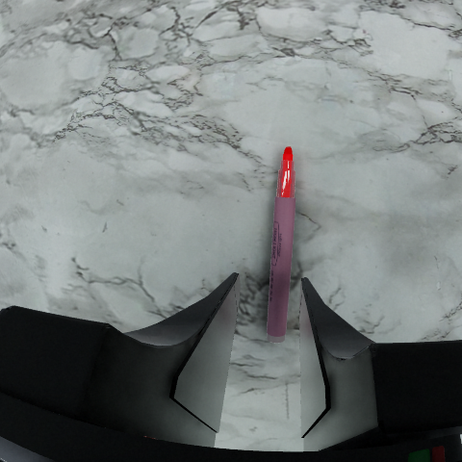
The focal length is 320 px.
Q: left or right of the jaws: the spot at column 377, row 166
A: Right.
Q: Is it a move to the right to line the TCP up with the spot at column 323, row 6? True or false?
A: True.
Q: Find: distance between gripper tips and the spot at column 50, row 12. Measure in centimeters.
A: 25.0 centimeters.
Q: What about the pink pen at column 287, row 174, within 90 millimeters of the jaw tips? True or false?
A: True.
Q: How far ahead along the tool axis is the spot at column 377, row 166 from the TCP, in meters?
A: 0.054 meters.
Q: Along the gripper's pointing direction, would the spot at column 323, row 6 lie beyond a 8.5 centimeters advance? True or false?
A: True.
